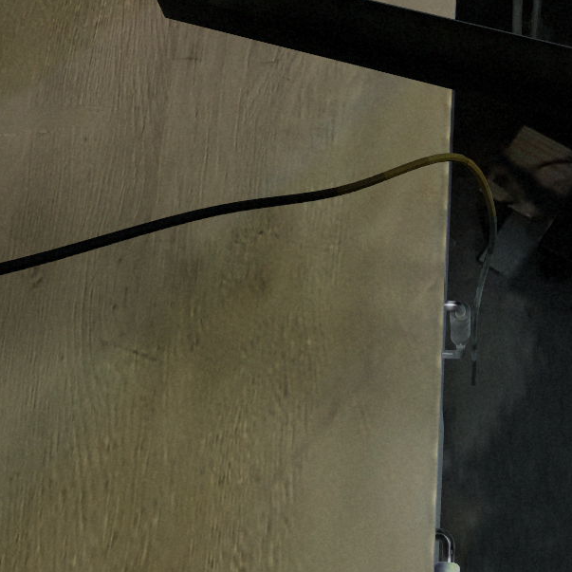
Could you estimate how far the surface at 224,235 is from the camera? [inches] Round it. Reply in plain English.
It's about 27 in away.
Please tell me the depth of the surface at 139,238 as seen from the camera. [inches] Round it. Reply in plain English.
I'd estimate 28 in.
The surface at 195,420 to the surface at 139,238, how far? [inches] Round it. Reply in plain English.
It's about 6 in.
